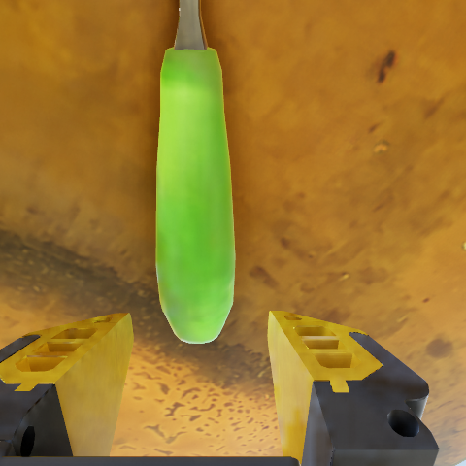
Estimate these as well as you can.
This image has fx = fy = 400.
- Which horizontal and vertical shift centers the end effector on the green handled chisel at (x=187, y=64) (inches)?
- left 0.1 inches, up 3.7 inches
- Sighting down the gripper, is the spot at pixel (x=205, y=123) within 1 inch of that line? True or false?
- false
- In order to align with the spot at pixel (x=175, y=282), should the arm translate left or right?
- left
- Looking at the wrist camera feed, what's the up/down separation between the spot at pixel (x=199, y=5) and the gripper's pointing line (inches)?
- up 4.3 inches
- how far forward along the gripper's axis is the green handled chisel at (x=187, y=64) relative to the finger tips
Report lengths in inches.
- 0.4 inches
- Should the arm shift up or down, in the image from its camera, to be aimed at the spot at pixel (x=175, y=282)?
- up
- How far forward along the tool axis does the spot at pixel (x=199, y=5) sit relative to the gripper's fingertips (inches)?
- 0.6 inches
